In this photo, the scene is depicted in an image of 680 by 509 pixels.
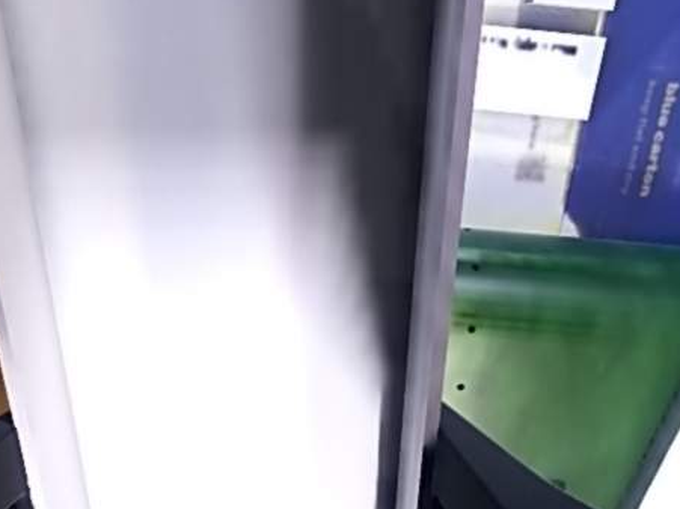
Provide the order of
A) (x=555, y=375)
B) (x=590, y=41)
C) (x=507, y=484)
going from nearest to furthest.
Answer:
(x=507, y=484) → (x=555, y=375) → (x=590, y=41)

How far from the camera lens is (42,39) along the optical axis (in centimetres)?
8.9

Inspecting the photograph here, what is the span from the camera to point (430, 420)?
0.095 meters

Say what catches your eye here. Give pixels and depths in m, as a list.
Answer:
- long white box (658, 496): 0.522 m

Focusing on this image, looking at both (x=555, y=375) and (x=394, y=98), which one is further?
(x=555, y=375)

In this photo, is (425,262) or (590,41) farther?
(590,41)

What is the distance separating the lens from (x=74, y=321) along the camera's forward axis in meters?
0.105

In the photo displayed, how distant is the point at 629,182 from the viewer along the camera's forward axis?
581 mm

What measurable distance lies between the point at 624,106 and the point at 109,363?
0.530 metres

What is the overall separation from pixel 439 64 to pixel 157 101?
0.034 metres

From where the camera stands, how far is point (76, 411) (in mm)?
111

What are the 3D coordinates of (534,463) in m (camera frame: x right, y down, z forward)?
(0.133, 0.144, 0.510)

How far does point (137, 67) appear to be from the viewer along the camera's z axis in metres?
0.091

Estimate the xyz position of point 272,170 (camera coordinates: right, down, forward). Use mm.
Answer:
(-9, -11, 97)

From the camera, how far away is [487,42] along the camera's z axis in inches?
20.73

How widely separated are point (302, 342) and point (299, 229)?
1.8 centimetres

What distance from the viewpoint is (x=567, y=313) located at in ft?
1.590
